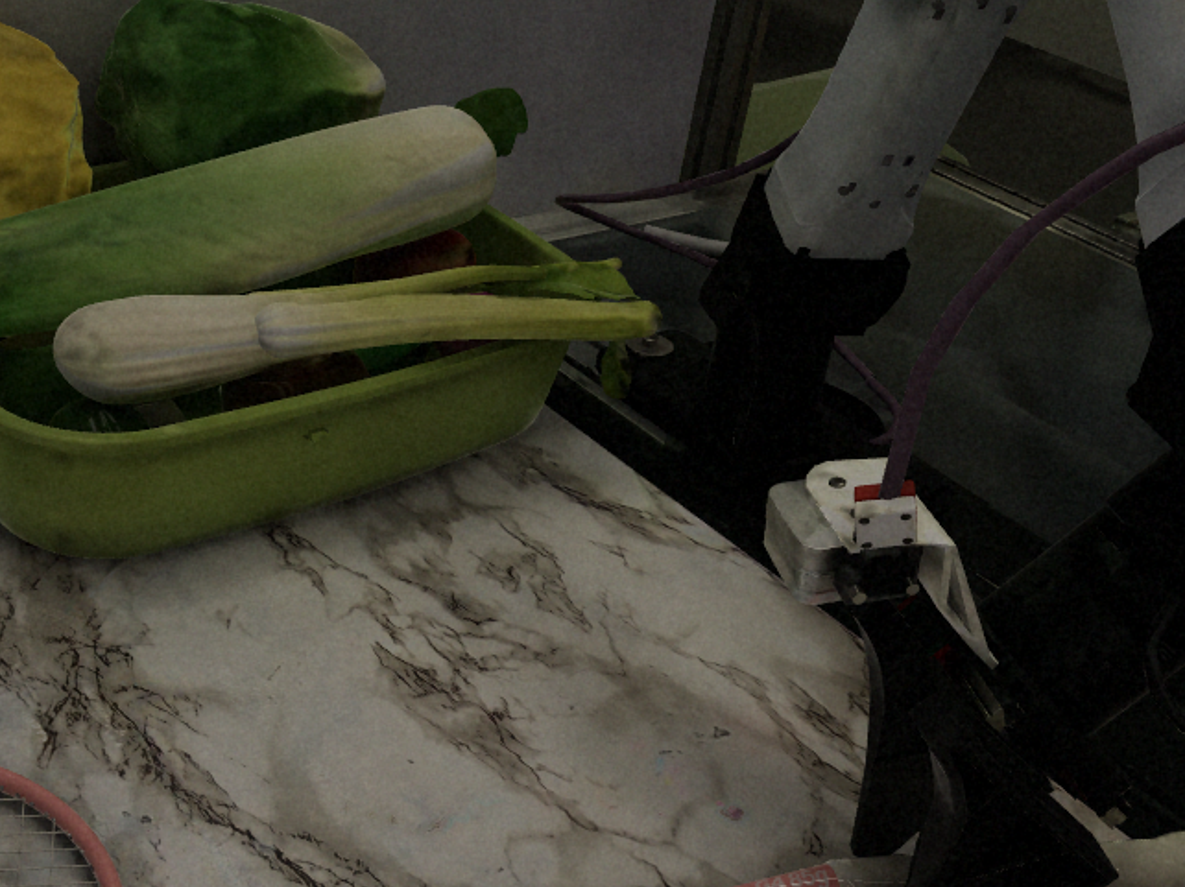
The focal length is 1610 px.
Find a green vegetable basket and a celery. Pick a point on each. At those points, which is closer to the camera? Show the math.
Green vegetable basket: pixel (405, 421), depth ≈ 78.6 cm
Celery: pixel (133, 338), depth ≈ 69.4 cm
Compare the depths: 69.4 < 78.6
Closer to the camera: celery
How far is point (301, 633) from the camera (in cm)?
70.8
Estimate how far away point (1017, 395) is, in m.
1.010
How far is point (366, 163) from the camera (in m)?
0.810
